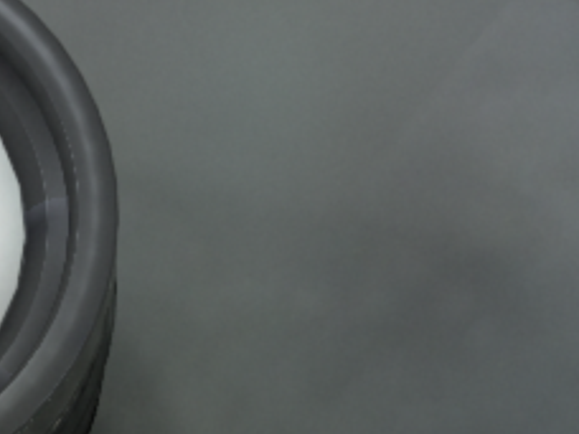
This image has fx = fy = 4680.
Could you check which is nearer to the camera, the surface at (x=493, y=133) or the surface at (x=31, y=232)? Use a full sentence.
Looking at the surface at (x=493, y=133) and the surface at (x=31, y=232), the camera sits closer to the surface at (x=31, y=232).
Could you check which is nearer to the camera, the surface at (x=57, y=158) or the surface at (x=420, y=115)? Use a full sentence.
Looking at the surface at (x=57, y=158) and the surface at (x=420, y=115), the camera sits closer to the surface at (x=57, y=158).
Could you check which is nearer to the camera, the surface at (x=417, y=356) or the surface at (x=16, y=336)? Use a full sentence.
Looking at the surface at (x=417, y=356) and the surface at (x=16, y=336), the camera sits closer to the surface at (x=16, y=336).
